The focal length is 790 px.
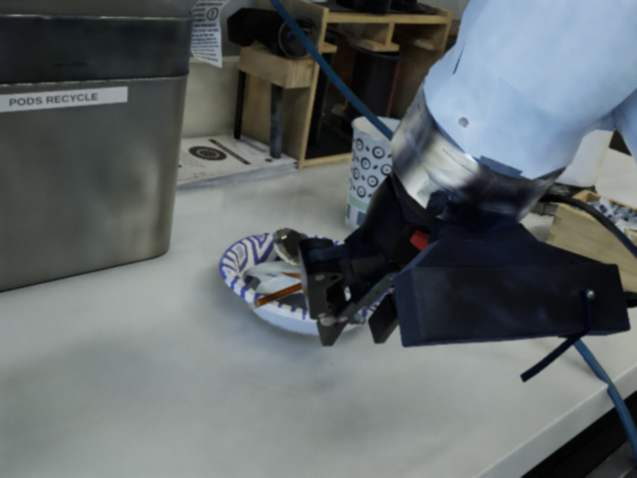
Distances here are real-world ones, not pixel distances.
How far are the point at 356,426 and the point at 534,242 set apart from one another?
0.623 feet

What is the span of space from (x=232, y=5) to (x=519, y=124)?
0.700 metres

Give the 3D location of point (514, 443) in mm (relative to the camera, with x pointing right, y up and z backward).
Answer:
(137, -144, -556)

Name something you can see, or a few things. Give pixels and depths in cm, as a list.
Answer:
- sealed plastic honey straw (286, 292): 61.1 cm
- flat printed slab (236, 154): 97.0 cm

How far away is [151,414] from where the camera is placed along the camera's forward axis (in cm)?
51.5

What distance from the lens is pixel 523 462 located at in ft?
1.883

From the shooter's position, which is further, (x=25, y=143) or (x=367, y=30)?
(x=367, y=30)

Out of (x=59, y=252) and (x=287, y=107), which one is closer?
(x=59, y=252)

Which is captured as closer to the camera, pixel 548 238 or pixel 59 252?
pixel 59 252

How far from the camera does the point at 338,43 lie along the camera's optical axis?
1.108 metres

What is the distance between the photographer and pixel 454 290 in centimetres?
39.1

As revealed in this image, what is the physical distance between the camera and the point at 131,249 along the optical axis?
2.246ft

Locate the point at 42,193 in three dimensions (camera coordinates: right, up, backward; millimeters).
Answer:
(-209, 34, -601)

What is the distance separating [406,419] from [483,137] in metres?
0.252

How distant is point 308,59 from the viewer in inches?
36.57

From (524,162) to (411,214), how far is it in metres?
0.078

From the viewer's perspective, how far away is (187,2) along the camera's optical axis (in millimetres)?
944

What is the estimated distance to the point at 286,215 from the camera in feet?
2.790
